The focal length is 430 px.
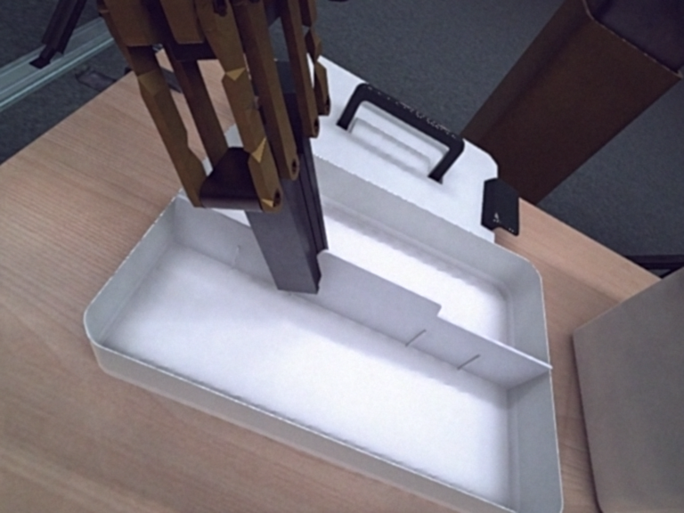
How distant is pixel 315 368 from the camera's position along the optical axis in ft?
0.717

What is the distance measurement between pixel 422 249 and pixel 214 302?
14.8 centimetres

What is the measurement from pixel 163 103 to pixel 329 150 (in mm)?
231

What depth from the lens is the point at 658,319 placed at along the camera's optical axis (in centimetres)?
30.4

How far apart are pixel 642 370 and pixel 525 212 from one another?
0.214m

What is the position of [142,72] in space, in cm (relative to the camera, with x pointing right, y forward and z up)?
(-5.5, 11.8, 5.1)

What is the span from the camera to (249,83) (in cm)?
11.9

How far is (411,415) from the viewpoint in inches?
8.82

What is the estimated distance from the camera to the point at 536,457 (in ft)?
0.703

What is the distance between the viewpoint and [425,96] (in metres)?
1.868

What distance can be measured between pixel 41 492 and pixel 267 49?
20.4 cm

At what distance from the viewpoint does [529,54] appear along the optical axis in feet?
2.237

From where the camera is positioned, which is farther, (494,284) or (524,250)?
(524,250)

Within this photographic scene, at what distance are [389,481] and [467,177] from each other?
0.296 metres

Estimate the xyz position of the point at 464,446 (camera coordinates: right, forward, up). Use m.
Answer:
(0.065, 0.225, -0.101)

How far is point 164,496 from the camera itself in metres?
0.200

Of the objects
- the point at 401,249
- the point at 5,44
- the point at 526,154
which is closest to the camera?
the point at 401,249

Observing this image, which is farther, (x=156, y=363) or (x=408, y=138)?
(x=408, y=138)

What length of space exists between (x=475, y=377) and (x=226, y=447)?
0.146 m

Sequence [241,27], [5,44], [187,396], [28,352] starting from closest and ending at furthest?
1. [241,27]
2. [187,396]
3. [28,352]
4. [5,44]

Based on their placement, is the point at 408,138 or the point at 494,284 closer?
the point at 494,284

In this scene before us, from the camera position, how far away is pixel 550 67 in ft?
1.946

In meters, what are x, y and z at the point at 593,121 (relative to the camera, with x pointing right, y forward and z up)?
(0.370, 0.625, 0.198)
